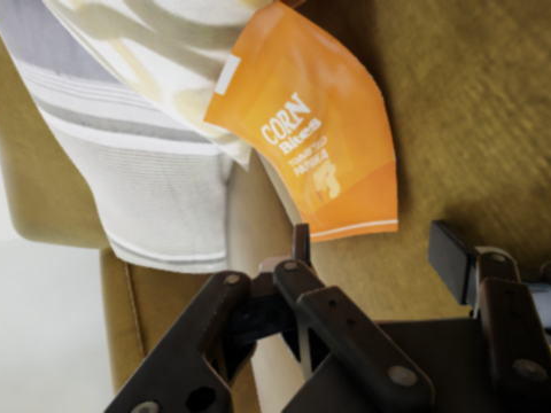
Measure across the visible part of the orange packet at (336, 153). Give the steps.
Actual span ≈ 12.9 cm
Opposite edges: (236, 40), (397, 221)
Apparent span = √((397 - 236)² + (221 - 40)²) = 242 px
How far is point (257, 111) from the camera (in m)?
0.232
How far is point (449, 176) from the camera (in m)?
0.158
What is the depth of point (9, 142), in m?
0.691
